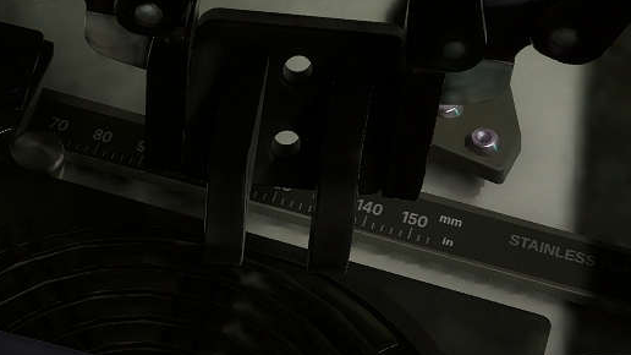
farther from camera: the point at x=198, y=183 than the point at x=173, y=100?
yes
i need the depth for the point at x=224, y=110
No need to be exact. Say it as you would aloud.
forty centimetres
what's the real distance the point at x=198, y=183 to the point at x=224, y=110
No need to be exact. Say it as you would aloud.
seven centimetres
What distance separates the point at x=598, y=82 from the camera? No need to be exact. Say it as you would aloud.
fifty-one centimetres
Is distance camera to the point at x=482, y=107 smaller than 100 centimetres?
yes
